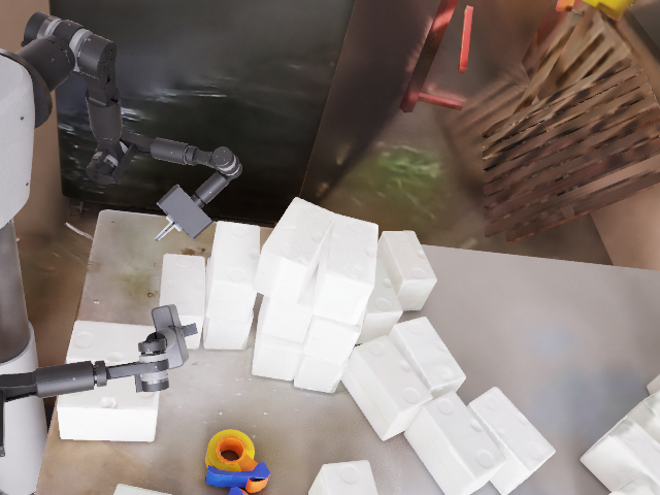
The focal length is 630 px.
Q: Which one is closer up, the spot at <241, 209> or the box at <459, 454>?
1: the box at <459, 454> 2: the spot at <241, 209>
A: 1
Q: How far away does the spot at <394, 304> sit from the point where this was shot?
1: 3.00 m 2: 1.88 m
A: 2
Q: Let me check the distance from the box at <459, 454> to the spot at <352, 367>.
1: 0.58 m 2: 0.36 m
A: 2
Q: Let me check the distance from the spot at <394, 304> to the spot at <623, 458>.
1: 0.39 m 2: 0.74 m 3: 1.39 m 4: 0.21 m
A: 2
